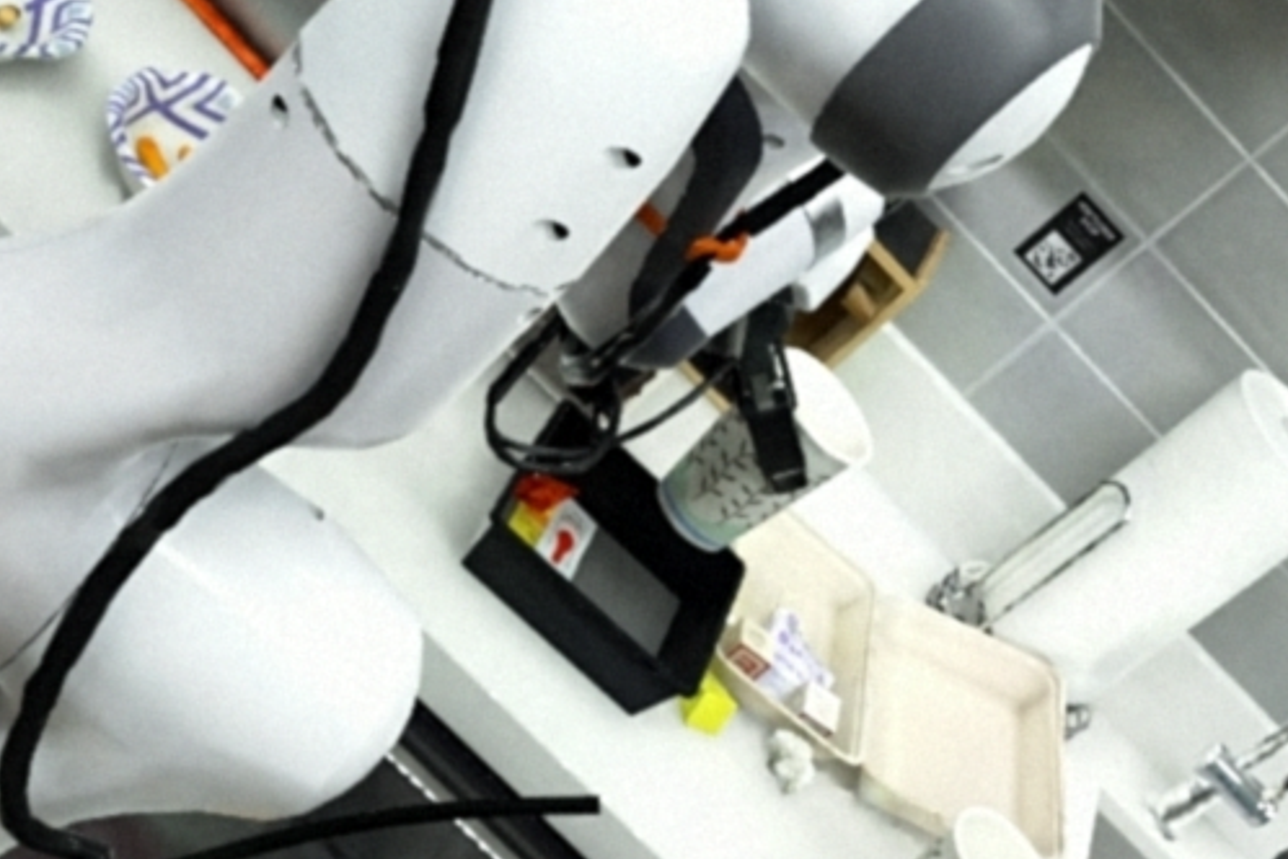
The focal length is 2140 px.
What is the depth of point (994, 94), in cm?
63.8
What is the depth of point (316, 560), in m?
0.726
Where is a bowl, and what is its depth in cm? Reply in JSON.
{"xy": [58, 3], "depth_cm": 133.4}
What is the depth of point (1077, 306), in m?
1.737
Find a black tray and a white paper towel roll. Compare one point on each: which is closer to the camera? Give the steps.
Black tray: at (665, 635), depth ≈ 144.6 cm
White paper towel roll: at (1211, 467), depth ≈ 159.1 cm
Depths: 144.6 < 159.1
Closer: black tray
